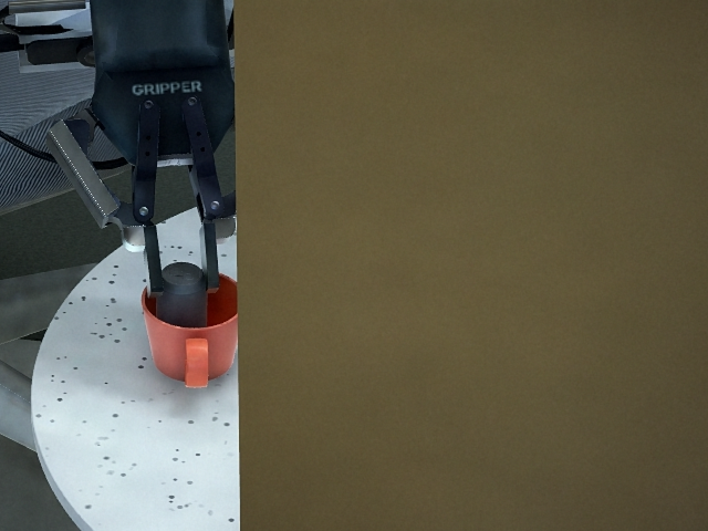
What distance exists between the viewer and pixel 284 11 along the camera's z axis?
1.258 meters

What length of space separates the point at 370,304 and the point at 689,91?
188 millimetres

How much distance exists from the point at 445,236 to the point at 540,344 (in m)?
0.071

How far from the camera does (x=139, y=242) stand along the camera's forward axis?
62.01 inches

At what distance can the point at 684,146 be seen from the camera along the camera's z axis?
1262 millimetres

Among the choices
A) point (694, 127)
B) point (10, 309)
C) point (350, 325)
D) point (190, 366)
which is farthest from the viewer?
point (10, 309)

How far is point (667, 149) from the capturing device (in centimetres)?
126.5

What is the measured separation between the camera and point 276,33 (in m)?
1.265

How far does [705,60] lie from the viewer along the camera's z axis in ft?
4.057

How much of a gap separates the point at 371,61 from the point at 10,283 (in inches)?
44.65

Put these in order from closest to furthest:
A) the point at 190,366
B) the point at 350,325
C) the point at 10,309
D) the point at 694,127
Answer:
the point at 694,127, the point at 350,325, the point at 190,366, the point at 10,309

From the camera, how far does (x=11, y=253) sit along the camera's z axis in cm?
266.4

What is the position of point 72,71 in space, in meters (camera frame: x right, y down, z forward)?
(-0.195, -0.135, 2.030)

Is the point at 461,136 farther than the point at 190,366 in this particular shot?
No

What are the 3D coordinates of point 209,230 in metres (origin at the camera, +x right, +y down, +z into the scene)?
(-0.078, -0.019, 1.579)

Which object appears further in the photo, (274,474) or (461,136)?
(274,474)

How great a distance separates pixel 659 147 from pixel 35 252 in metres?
1.465

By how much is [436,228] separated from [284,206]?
0.069m

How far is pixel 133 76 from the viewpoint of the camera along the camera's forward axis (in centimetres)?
159.2

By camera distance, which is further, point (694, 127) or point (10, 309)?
point (10, 309)

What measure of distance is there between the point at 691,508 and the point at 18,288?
3.525ft

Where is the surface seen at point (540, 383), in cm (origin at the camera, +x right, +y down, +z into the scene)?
(8.6, 5.4, 134.7)

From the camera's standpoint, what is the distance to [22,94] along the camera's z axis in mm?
2003
